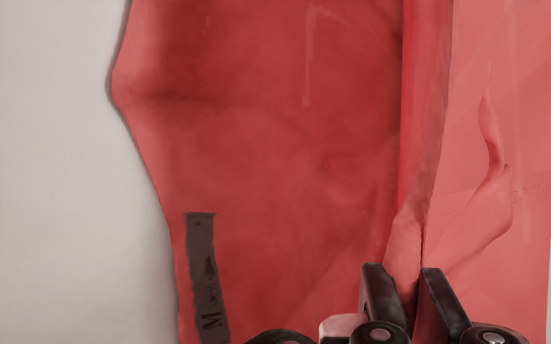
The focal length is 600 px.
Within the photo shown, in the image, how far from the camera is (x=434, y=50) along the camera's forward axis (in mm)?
179

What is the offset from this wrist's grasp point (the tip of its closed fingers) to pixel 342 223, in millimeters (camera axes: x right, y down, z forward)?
(-2, -11, 121)

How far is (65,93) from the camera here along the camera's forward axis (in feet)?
0.711

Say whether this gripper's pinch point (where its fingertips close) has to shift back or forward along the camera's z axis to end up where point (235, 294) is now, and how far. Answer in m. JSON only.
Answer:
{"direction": "forward", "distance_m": 0.099}

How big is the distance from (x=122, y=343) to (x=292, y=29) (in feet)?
0.490

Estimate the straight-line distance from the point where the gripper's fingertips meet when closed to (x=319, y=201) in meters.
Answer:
0.116

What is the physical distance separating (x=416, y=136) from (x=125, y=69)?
11.0cm

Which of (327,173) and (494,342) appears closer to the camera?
(494,342)

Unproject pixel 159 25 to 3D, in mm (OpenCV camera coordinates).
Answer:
(-43, -55, 225)

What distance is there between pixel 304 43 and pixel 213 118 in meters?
0.054

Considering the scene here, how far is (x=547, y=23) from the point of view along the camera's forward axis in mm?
347

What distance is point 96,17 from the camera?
218 millimetres

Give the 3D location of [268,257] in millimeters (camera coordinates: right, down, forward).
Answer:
(-3, 39, 273)

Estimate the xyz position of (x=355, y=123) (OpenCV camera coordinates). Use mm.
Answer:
(38, -23, 288)

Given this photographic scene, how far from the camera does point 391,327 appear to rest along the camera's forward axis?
0.402 feet

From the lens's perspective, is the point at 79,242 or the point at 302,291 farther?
the point at 302,291

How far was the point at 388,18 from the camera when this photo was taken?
0.285 m

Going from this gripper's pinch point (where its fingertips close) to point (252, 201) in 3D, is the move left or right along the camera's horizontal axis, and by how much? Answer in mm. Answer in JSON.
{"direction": "left", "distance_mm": 43}

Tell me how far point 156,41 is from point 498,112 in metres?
0.201

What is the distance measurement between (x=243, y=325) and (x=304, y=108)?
10.1cm

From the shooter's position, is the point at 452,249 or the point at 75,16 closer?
the point at 75,16

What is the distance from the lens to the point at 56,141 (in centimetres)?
21.8

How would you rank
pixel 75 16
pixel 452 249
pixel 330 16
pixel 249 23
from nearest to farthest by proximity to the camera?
pixel 75 16
pixel 249 23
pixel 330 16
pixel 452 249

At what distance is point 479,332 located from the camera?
12.2cm

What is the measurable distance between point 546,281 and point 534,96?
4.95 inches

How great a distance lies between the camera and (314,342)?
0.117 m

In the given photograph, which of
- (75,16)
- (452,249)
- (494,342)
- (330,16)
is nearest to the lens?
(494,342)
